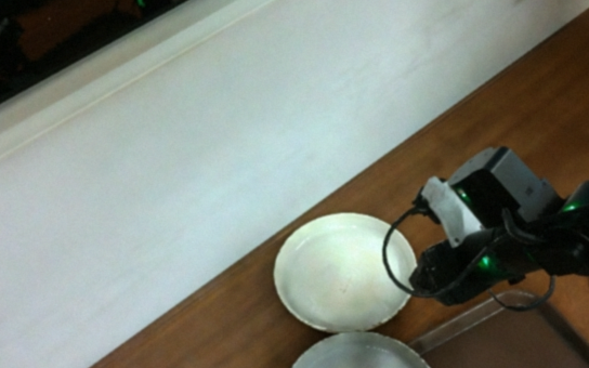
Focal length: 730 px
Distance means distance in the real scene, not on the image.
- point x=391, y=241 to point x=321, y=150 dist: 0.156 m
- farther from camera (point x=415, y=143 vs point x=273, y=353): point x=415, y=143
- est. distance point x=273, y=353 to point x=415, y=143: 0.403 m
